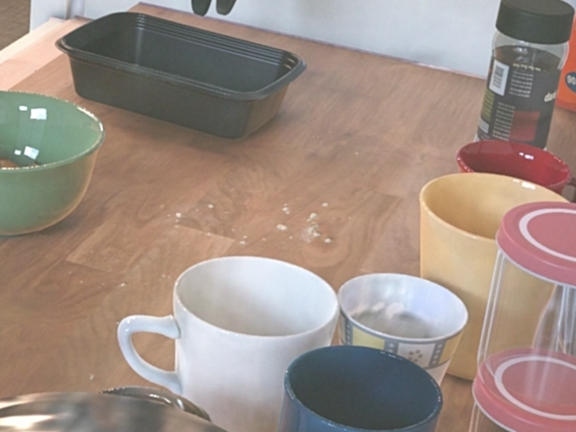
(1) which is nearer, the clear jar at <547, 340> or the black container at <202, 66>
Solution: the clear jar
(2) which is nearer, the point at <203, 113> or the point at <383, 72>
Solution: the point at <203, 113>
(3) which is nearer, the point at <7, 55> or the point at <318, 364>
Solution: the point at <318, 364>
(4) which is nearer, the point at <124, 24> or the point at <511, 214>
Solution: the point at <511, 214>
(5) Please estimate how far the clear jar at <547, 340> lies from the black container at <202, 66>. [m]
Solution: 0.74 m
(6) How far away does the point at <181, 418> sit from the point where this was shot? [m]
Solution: 0.78 m
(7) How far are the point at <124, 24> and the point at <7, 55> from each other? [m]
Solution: 0.18 m
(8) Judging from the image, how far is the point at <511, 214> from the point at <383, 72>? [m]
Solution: 0.76 m
